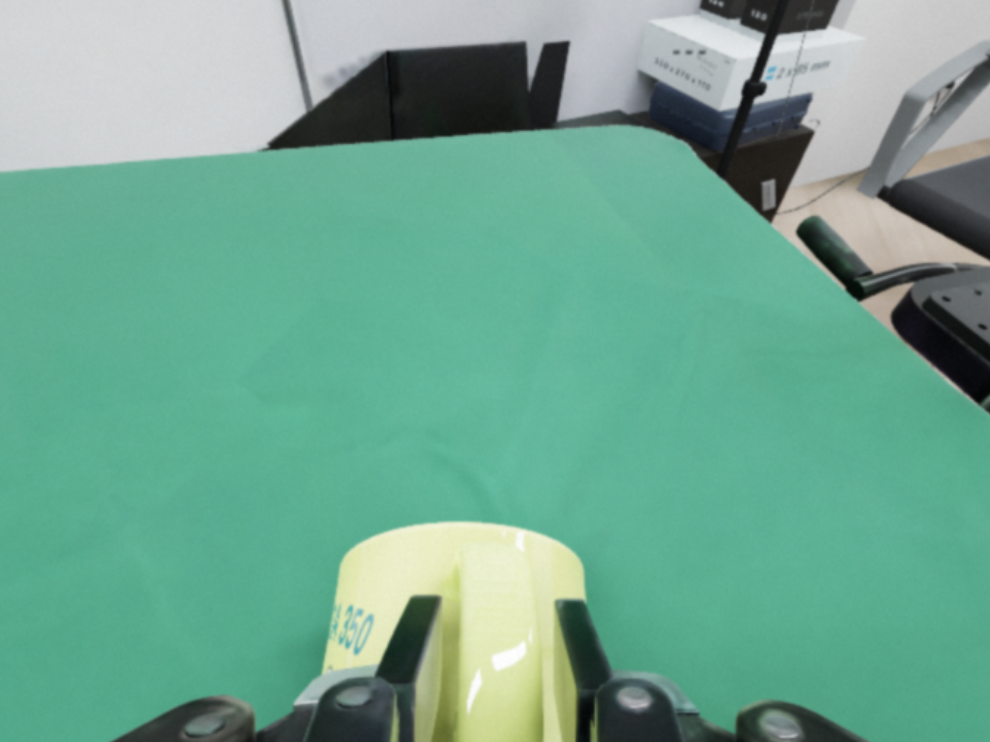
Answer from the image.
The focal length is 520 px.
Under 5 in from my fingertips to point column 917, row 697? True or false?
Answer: False
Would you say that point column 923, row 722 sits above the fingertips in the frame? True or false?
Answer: False
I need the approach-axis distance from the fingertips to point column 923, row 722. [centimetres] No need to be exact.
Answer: Approximately 8 cm
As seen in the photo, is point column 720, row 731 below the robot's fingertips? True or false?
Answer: True
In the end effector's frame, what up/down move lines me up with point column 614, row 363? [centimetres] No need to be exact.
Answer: 7 cm up
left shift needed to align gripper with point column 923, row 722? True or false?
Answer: False
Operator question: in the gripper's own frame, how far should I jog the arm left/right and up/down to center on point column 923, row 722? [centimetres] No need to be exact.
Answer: 16 cm to the right; 7 cm down
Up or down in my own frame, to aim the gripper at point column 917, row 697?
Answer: Down
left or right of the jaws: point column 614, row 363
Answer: Right
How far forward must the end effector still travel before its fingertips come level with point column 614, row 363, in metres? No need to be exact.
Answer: Approximately 0.20 m
